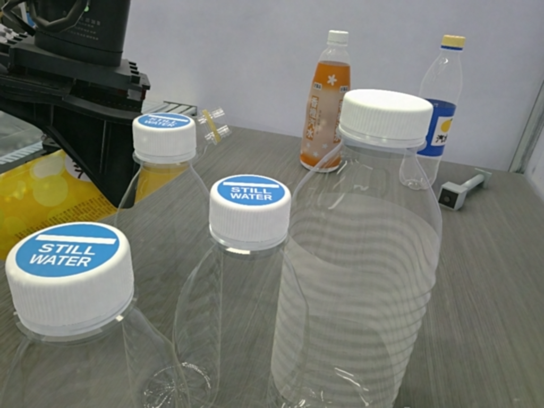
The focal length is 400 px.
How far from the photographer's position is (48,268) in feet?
0.326

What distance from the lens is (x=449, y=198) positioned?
591 mm

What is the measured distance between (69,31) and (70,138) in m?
0.071

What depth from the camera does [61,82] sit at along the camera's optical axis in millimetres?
280

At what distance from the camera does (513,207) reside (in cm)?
62.2

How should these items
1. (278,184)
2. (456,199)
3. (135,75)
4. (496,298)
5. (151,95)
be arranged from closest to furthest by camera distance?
1. (278,184)
2. (135,75)
3. (496,298)
4. (456,199)
5. (151,95)

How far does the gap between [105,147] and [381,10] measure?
2.265 feet

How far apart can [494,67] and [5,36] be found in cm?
80.3

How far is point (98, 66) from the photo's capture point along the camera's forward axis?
10.73 inches

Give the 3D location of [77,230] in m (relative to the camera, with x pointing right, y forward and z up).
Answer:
(-0.056, 0.115, -0.008)

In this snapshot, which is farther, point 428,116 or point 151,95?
point 151,95

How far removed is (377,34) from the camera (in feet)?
2.632

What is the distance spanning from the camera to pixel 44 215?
0.301 meters

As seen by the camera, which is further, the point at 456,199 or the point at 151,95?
the point at 151,95

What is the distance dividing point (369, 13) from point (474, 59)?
0.223m

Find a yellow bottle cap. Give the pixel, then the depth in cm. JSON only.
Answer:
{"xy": [449, 41], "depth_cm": 55.7}

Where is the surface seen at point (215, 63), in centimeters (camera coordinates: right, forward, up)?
(-13.0, 92.0, 32.3)

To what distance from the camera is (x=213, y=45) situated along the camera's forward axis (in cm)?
90.3
